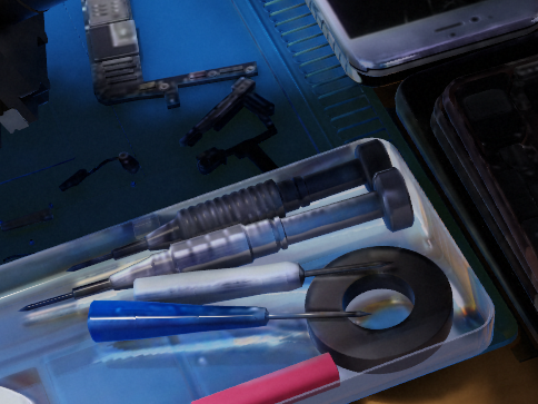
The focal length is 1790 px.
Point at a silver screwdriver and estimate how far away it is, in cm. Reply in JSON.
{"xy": [361, 173], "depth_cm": 59.6}
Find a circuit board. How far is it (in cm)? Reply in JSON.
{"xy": [123, 59], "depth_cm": 67.0}
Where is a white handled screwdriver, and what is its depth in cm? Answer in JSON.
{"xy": [189, 292], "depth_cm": 57.4}
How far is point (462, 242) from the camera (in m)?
0.602
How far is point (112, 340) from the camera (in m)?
0.573
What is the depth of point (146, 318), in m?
0.566
